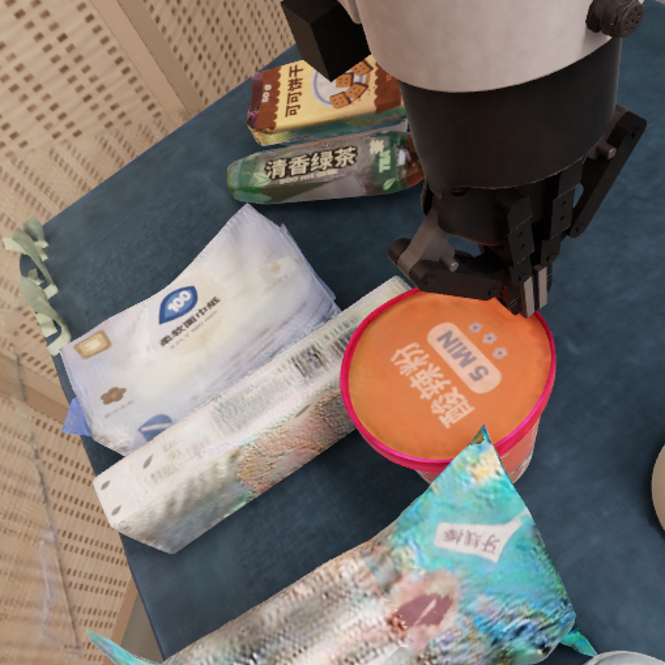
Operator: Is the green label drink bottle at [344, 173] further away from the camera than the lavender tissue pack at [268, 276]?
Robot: Yes.
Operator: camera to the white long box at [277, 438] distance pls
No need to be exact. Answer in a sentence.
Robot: The camera is 0.42 m from the white long box at [277, 438].
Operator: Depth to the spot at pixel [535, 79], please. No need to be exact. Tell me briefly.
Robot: Looks like 0.17 m.
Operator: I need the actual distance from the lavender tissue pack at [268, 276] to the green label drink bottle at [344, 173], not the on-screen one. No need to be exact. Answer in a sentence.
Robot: I get 0.16 m.
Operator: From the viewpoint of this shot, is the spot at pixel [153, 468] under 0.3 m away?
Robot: No.
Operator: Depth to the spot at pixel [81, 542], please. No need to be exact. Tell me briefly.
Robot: Around 1.11 m.
